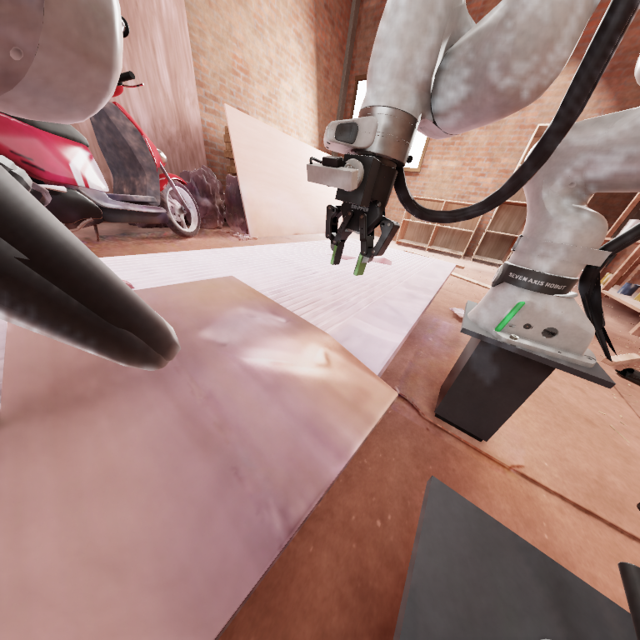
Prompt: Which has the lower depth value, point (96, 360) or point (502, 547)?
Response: That's point (502, 547).

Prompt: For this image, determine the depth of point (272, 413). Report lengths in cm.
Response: It's 22.2 cm away.

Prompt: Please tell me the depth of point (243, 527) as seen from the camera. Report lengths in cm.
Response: 14.4 cm, roughly.

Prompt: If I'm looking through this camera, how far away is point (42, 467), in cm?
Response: I'd estimate 15.7 cm.

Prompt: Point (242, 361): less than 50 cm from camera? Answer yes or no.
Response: yes

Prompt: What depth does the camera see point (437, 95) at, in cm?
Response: About 27.2 cm.

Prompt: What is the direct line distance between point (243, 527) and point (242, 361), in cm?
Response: Looks like 17.3 cm.

